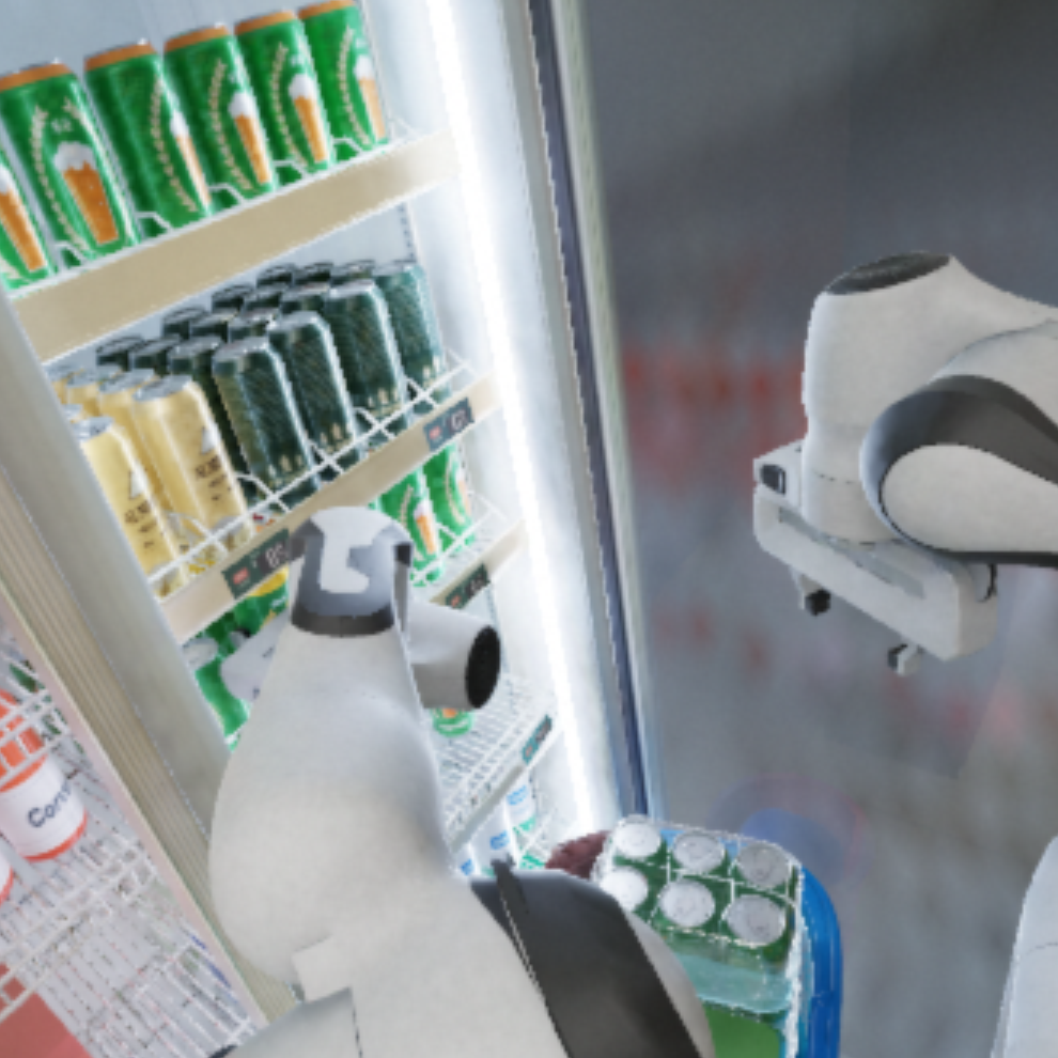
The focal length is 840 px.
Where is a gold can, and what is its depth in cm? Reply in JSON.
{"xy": [174, 418], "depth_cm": 72.0}
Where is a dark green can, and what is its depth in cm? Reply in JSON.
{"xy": [293, 338], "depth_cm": 79.9}
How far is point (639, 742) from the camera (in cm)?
117.7
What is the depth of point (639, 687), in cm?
111.9
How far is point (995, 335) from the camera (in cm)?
48.6
